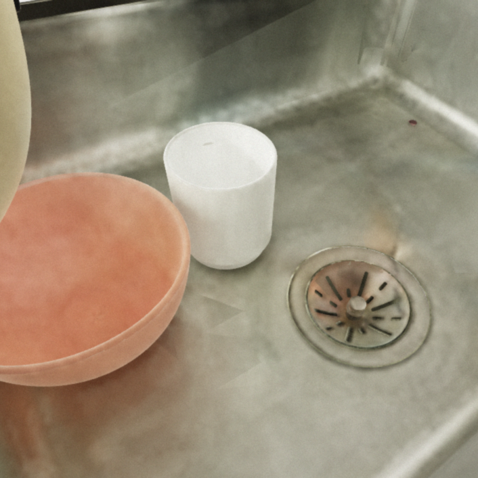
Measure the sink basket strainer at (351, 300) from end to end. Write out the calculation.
Actual size ≈ 8.5 cm
Endpoints: (310, 280), (406, 328)
Size in pixels = √((406 - 310)² + (328 - 280)²) = 107 px
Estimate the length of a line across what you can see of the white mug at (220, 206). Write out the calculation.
Actual size ≈ 11.4 cm
Endpoints: (220, 121), (220, 269)
Size in pixels = 269 - 121 = 148 px
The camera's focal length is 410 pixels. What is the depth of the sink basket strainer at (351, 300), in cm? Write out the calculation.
Distance = focal length × actual size / size in pixels = 410 × 8.5 / 107 = 32.6 cm
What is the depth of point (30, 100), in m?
0.121
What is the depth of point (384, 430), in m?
0.265
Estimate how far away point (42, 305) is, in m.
0.297
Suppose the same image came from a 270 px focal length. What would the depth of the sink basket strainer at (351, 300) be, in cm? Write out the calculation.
Distance = focal length × actual size / size in pixels = 270 × 8.5 / 107 = 21.4 cm
